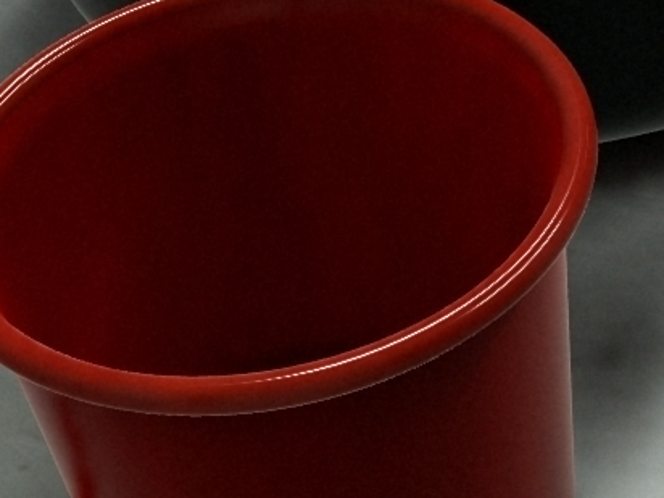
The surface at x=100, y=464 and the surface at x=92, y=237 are 55 millimetres apart.
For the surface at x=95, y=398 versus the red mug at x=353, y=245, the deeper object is the red mug at x=353, y=245.
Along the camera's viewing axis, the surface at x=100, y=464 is 195 millimetres out.
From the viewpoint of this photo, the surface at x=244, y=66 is 240 millimetres away.
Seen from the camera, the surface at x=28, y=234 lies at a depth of 224 millimetres.
